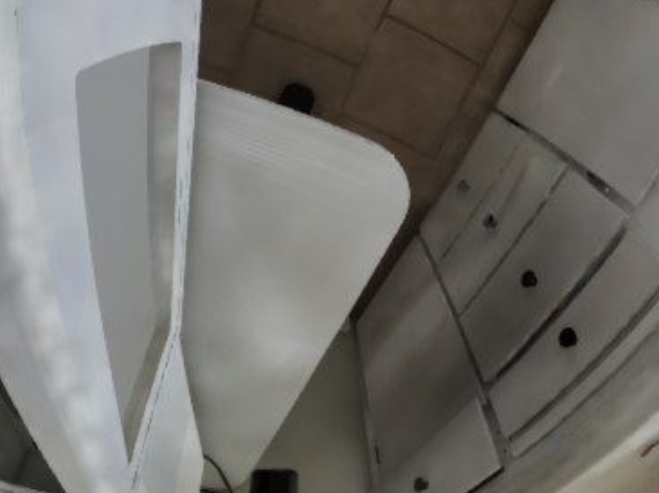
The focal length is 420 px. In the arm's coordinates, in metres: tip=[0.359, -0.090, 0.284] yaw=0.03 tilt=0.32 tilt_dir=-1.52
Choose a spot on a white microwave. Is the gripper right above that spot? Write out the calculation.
White microwave: at (92, 233)
Where the gripper would land: (291, 123)
Gap right in the picture ~ -0.094 m
Gap up in the picture ~ 0.017 m, after correcting for the viewing angle (in raw pixels, the point is below the landing spot)
Picture right, in the arm's axes = (cos(yaw), sin(yaw)) = (cos(0.03), sin(0.03)) = (1.000, 0.030)
Picture up, in the arm's axes = (-sin(yaw), cos(yaw)) = (-0.030, 1.000)
Move = gap right * picture right + gap up * picture up = -0.094 * (1.000, 0.030) + 0.017 * (-0.030, 1.000) = (-0.095, 0.014) m
New position = tip + move = (0.359, -0.090) + (-0.095, 0.014) = (0.264, -0.076) m
Distance to move = sqrt((-0.095)**2 + 0.014**2) = 0.096 m
Lined up (within 0.02 m)? 0.096 >= 0.02, so no
